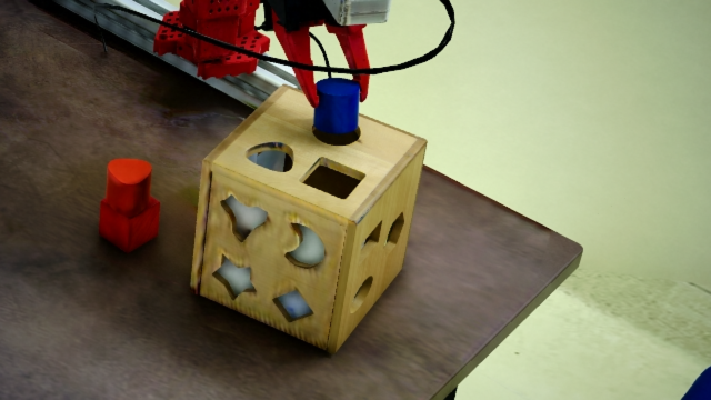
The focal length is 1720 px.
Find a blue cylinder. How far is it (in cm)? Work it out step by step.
Pixel: (331, 111)
Endpoints: (335, 133), (337, 77)
Apparent size = √((337 − 335)² + (133 − 77)²) = 56 px
Real size ≈ 4.7 cm
Distance = focal length × real size ÷ apparent size = 1720 × 4.7 ÷ 56 = 144.4 cm
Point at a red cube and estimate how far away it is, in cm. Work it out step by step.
Pixel: (140, 233)
Endpoints: (99, 224), (158, 224)
Apparent size = 158 − 99 = 59 px
Real size ≈ 5.1 cm
Distance = focal length × real size ÷ apparent size = 1720 × 5.1 ÷ 59 = 148.7 cm
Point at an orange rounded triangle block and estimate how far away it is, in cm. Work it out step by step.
Pixel: (128, 187)
Endpoints: (127, 216), (130, 159)
Apparent size = √((130 − 127)² + (216 − 159)²) = 57 px
Real size ≈ 4.9 cm
Distance = focal length × real size ÷ apparent size = 1720 × 4.9 ÷ 57 = 147.9 cm
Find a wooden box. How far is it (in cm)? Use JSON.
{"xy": [278, 133], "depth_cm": 141.3}
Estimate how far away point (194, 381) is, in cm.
137.2
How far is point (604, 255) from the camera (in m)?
2.780
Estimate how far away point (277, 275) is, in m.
1.400
